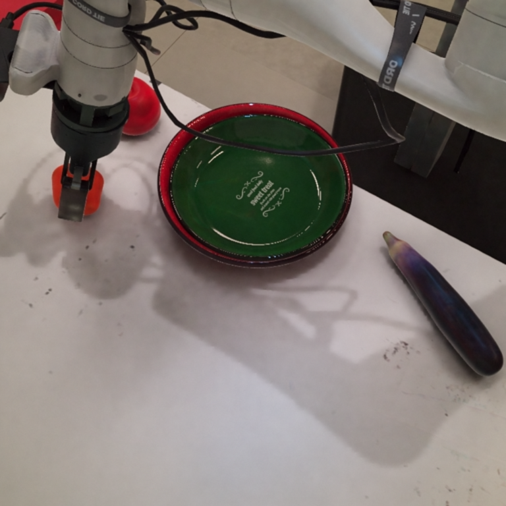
Prompt: What's the minimum gripper opening that fits around the purple eggplant?
Response: Around 4.1 centimeters.

Prompt: Guess how far the purple eggplant is from the lens.
Response: Around 73.7 centimeters.

Prompt: Find the distance between the red plate at (173, 153) and the camera.
Response: Around 86.4 centimeters.

Prompt: The purple eggplant — how long is it?
Response: Around 20.8 centimeters.

Prompt: What's the as-the-crow-flies distance from the red plate at (173, 153) to the purple eggplant at (490, 358)?
Response: Around 45.7 centimeters.

